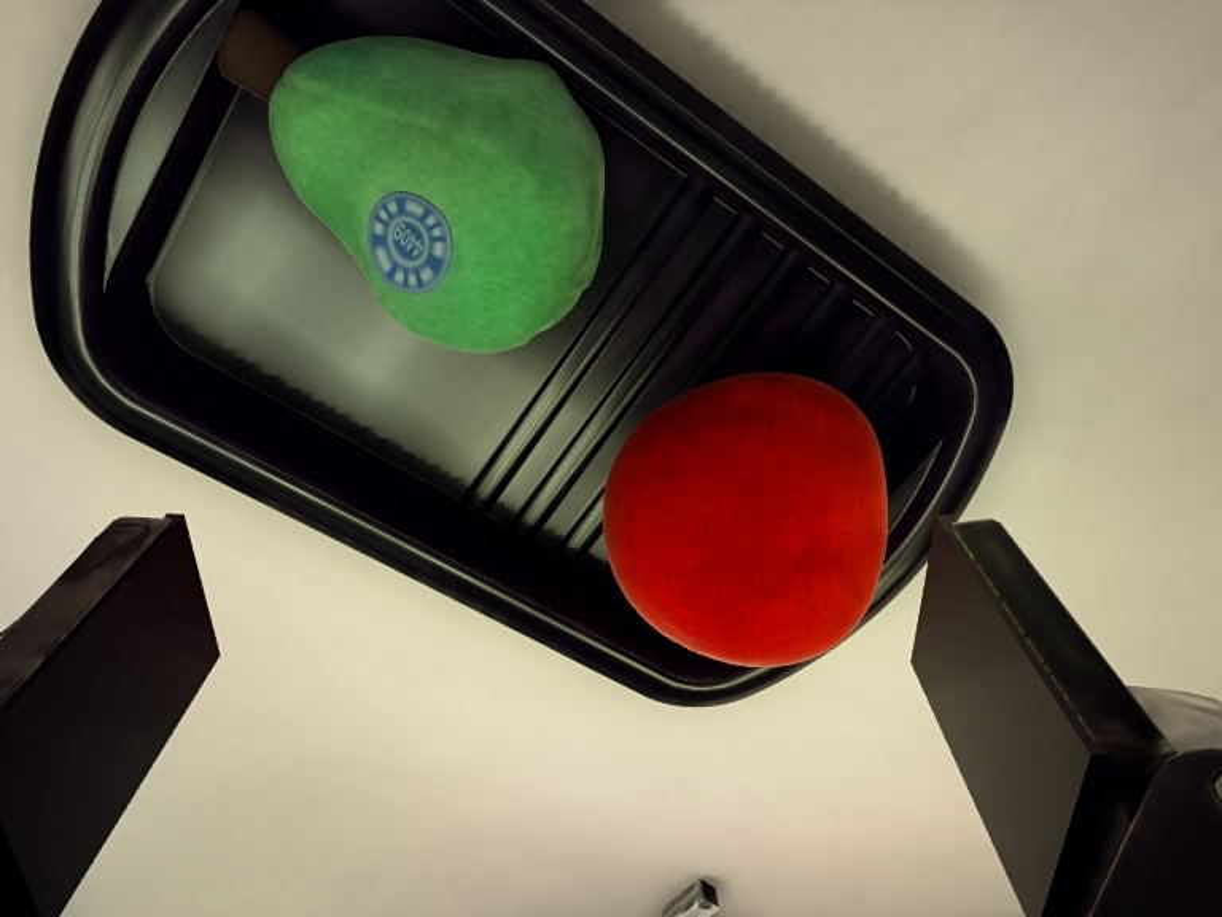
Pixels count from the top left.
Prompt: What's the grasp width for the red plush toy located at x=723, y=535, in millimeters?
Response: 72 millimeters

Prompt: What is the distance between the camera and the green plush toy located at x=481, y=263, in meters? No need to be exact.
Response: 0.19 meters

